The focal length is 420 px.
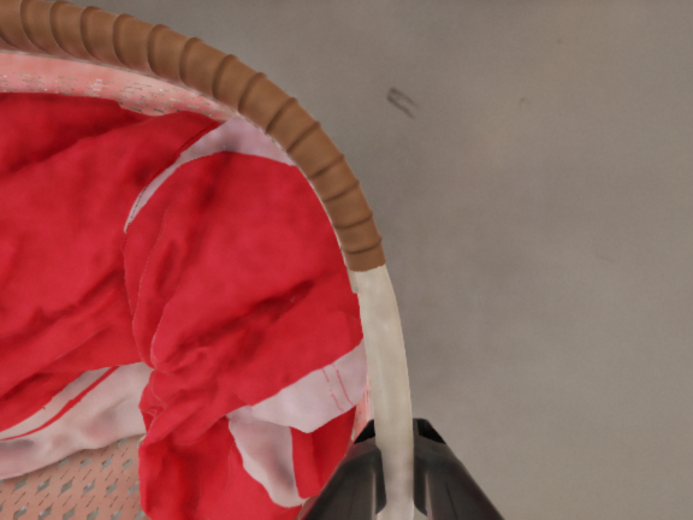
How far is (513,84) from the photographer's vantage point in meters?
0.288

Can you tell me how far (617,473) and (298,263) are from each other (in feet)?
1.289

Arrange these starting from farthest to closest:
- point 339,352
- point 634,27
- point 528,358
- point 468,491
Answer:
point 528,358
point 634,27
point 339,352
point 468,491

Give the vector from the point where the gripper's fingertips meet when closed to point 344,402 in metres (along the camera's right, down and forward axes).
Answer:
(-0.016, 0.002, 0.049)

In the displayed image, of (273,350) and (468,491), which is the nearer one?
(468,491)

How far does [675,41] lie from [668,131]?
0.196 ft

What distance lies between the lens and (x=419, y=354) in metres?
0.362

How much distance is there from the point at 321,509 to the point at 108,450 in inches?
9.86

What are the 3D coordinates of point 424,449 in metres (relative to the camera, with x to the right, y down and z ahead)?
(0.019, 0.047, 0.102)

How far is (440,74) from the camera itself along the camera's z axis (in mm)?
291

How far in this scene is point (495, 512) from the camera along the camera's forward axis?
2.89 inches

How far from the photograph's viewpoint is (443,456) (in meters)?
0.097

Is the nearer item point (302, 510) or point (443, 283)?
point (302, 510)

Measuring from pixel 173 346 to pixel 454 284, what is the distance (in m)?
0.217

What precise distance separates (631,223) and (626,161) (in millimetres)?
48

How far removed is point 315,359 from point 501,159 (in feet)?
0.702

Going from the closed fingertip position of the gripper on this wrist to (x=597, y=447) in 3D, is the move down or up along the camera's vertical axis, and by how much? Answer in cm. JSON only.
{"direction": "down", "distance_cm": 11.8}

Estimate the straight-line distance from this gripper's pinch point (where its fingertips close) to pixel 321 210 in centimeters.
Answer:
11.3

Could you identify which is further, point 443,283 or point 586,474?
point 586,474

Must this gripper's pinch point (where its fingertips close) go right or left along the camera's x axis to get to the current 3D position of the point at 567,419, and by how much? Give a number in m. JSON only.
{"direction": "right", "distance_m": 0.187}

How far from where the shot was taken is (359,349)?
178 mm

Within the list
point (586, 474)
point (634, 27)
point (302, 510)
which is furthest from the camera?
point (586, 474)

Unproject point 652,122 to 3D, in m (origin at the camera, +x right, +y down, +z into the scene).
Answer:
(0.222, -0.100, 0.284)

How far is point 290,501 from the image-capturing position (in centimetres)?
20.5

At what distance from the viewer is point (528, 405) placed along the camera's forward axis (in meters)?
0.367

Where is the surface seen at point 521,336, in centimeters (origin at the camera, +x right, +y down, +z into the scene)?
(15.0, 6.5, 34.7)

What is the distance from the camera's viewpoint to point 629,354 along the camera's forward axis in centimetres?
34.2
